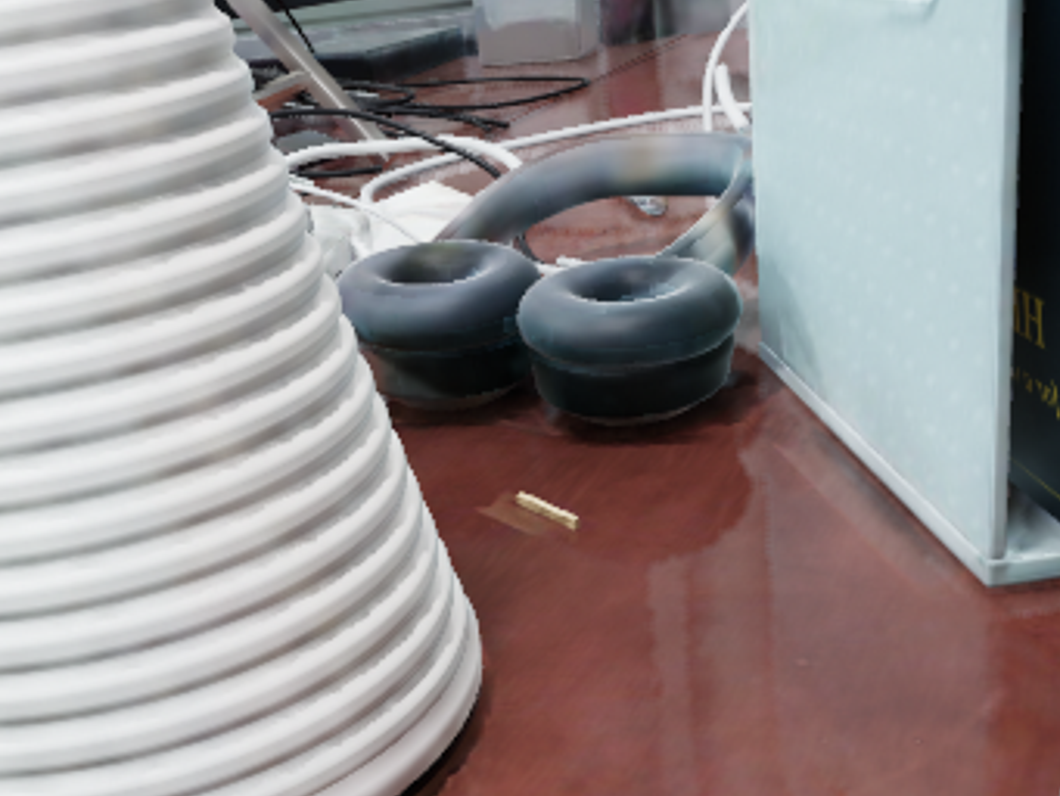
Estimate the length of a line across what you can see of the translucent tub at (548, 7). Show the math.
Real span ~ 13.3 cm
Edges: (476, 17), (596, 6)
Span in the image = sqrt((596 - 476)**2 + (17 - 6)**2) = 121 px
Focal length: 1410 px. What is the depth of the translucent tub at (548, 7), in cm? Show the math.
Distance from the camera = focal length * real span / span in the image = 1410 * 13.3 / 121 = 155.0 cm
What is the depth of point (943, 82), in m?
0.339
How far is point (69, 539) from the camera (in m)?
0.265
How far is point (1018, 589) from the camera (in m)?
0.355
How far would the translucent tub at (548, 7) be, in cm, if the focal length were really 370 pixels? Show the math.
Distance from the camera = focal length * real span / span in the image = 370 * 13.3 / 121 = 40.7 cm
